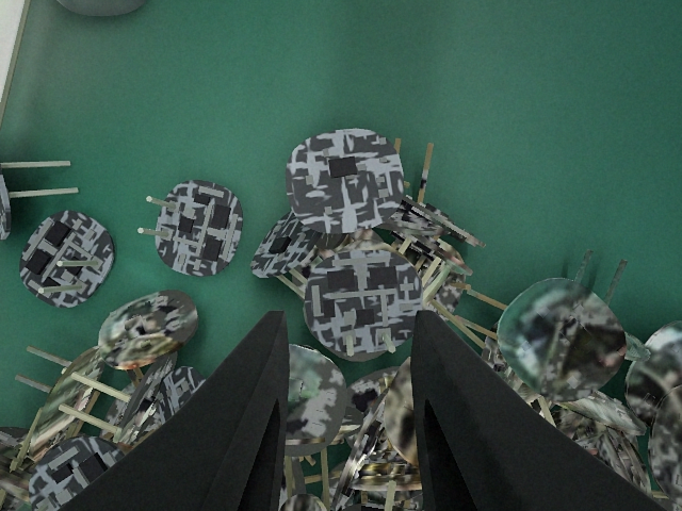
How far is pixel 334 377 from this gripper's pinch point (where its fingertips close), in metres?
0.019

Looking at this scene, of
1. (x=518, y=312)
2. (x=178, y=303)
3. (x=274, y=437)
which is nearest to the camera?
(x=274, y=437)

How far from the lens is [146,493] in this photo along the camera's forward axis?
39 millimetres

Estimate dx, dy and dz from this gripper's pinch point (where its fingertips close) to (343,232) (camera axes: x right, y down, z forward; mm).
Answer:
(-1, -20, 16)

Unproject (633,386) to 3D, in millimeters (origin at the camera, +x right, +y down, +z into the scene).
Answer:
(67, 30, 109)

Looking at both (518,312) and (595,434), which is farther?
(595,434)

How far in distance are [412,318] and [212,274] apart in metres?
0.056

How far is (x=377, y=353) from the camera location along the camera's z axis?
4.17 inches

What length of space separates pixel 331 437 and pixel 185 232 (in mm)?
65

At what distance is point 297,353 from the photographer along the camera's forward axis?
0.102 meters

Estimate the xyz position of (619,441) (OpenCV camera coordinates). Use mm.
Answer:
(65, 43, 110)

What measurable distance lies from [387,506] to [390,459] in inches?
0.73

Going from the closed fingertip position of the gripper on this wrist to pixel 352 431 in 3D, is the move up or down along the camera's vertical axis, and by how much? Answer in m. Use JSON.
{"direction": "down", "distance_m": 0.024}

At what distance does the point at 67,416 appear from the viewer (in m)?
0.113

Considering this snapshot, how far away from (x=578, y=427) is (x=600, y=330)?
0.130ft

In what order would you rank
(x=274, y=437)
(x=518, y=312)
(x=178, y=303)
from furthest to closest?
(x=178, y=303) > (x=518, y=312) > (x=274, y=437)

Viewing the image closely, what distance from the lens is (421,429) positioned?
77 millimetres

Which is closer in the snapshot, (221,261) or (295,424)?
(295,424)

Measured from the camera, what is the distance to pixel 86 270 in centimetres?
12.7

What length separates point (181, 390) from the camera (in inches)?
4.29

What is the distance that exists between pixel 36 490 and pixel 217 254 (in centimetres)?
6.4

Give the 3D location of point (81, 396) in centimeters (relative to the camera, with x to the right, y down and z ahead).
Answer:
(-6.2, 3.4, 11.3)

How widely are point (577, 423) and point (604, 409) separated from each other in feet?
0.047

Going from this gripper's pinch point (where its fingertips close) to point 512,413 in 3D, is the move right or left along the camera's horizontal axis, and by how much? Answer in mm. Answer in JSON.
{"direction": "right", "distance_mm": 16}

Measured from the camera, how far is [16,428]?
123 mm

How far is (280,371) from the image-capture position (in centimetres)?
7.6

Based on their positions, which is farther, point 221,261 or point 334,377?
point 221,261
